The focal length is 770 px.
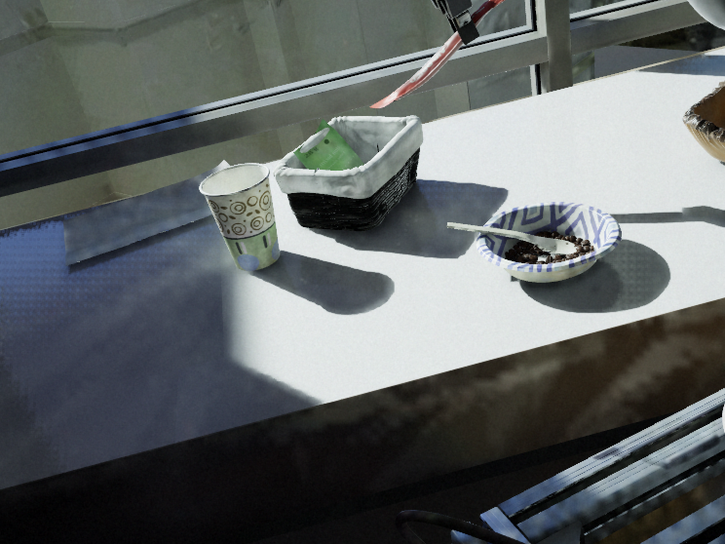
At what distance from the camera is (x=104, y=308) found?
0.962 m

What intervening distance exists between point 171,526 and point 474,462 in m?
0.313

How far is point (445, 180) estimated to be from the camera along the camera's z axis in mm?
1090

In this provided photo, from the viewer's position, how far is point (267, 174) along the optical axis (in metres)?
0.931

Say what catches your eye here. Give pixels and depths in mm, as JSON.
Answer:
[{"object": "black basket", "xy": [335, 200], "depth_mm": 994}, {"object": "patterned bowl", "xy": [568, 215], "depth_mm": 886}, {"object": "spoon", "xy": [540, 243], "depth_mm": 867}, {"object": "patterned paper cup", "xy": [248, 236], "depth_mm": 940}, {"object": "red stick packet", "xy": [413, 83], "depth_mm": 992}, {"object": "rectangular sheet", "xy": [166, 200], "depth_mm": 1219}]

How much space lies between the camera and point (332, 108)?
4.544 ft

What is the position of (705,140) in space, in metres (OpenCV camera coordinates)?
(0.416, -0.159, 0.947)

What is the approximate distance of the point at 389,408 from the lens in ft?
2.419

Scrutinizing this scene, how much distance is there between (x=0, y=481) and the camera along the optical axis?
71.4 centimetres

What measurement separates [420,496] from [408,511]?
1106 mm

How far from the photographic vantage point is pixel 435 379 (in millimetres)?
730

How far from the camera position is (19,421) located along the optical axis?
0.789 m

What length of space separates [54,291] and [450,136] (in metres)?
0.635

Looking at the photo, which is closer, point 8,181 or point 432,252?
point 432,252

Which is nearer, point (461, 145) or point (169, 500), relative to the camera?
point (169, 500)

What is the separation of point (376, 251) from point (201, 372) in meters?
0.274

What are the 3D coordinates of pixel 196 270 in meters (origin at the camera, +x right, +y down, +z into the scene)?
(-0.216, -0.002, 1.002)

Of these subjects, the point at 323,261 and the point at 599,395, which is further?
the point at 323,261
